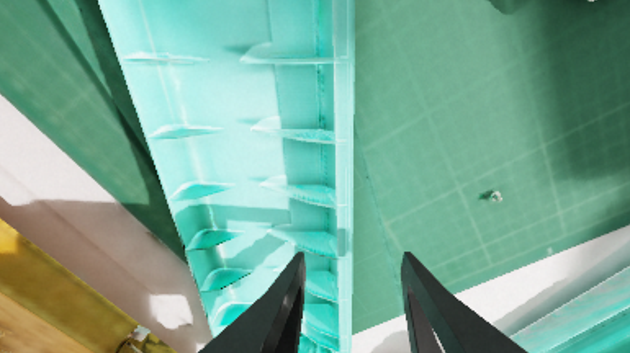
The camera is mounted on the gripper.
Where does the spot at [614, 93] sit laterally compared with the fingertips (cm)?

right 13.8

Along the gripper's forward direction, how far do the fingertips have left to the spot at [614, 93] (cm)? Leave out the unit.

6.7

